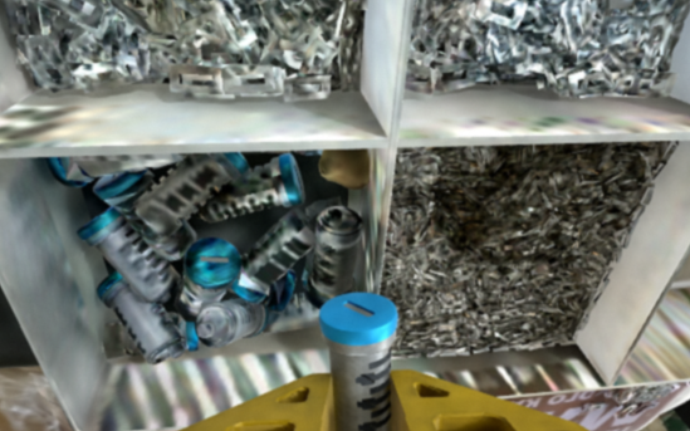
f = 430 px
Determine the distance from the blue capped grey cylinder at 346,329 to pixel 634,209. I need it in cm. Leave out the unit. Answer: 10.0
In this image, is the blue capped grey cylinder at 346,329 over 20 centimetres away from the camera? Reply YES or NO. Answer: NO.
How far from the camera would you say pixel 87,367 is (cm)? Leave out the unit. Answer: 12.6
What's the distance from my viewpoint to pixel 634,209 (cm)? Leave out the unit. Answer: 12.7
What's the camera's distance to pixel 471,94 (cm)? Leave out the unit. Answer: 11.4
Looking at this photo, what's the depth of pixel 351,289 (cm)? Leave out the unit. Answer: 12.7
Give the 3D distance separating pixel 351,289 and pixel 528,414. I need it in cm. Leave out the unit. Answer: 6.6
